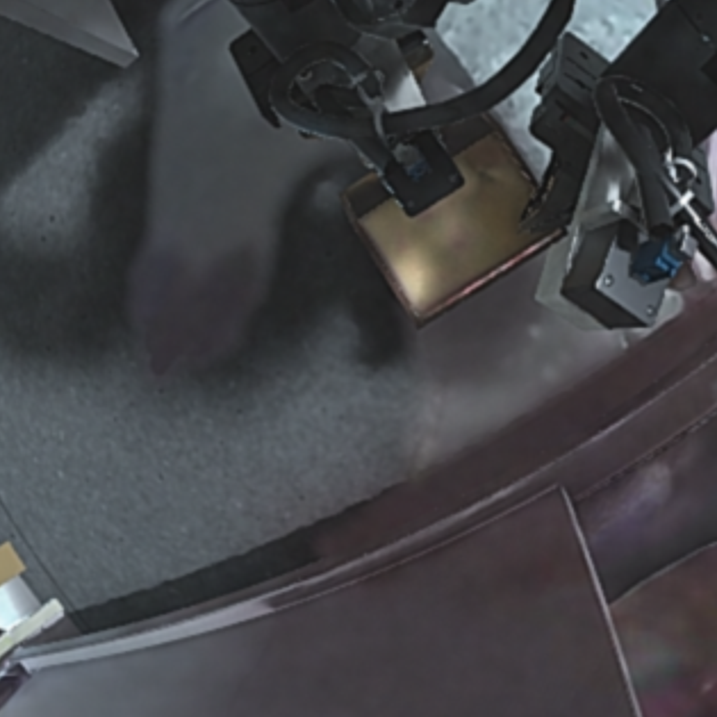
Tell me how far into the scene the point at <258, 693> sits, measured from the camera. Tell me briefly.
The depth is 0.282m.
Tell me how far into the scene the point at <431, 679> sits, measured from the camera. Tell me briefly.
The depth is 0.226m.
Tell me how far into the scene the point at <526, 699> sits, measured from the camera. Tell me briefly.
The depth is 0.182m.
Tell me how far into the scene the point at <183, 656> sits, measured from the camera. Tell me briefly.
The depth is 0.371m.
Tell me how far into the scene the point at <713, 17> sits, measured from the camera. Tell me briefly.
The depth is 0.151m.
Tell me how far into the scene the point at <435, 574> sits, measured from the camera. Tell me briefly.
The depth is 0.312m.
